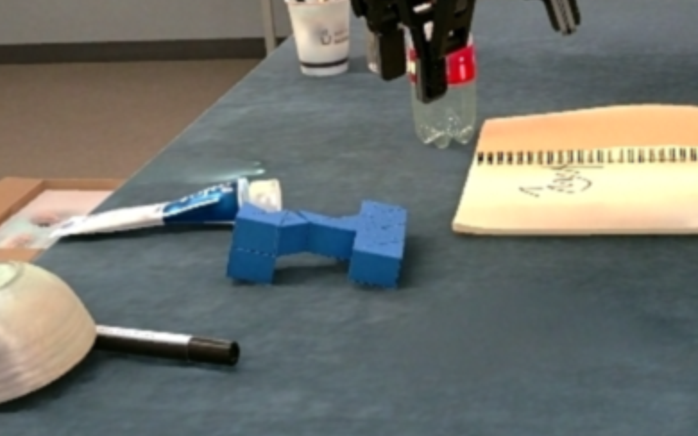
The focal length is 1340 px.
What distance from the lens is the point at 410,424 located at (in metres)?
0.742

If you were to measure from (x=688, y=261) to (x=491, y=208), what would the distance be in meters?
0.168

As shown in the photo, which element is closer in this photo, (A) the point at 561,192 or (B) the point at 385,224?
(B) the point at 385,224

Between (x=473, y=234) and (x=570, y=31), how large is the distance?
32.0 centimetres

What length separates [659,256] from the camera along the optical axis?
0.927 m

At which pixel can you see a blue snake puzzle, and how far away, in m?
(380, 240), 0.927 m

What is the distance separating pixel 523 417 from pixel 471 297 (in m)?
0.162

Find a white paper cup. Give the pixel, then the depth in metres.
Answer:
[315, 49], 1.437 metres

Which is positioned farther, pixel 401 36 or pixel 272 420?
pixel 401 36

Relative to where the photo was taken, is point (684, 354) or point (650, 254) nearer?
point (684, 354)

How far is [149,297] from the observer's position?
93.4 centimetres

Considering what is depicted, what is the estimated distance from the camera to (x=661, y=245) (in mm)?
944

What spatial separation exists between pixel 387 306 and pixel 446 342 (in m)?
0.069

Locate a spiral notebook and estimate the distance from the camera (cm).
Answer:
(541, 170), 108.8 cm

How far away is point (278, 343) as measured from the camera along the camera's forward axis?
850 mm

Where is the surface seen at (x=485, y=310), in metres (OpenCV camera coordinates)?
(0.089, 0.060, 0.870)

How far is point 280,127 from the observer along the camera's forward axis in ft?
4.216

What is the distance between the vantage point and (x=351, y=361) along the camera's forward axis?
818 millimetres

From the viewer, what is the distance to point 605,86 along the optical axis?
1326mm

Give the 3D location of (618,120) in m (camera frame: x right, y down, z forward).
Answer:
(0.237, -0.086, 1.172)
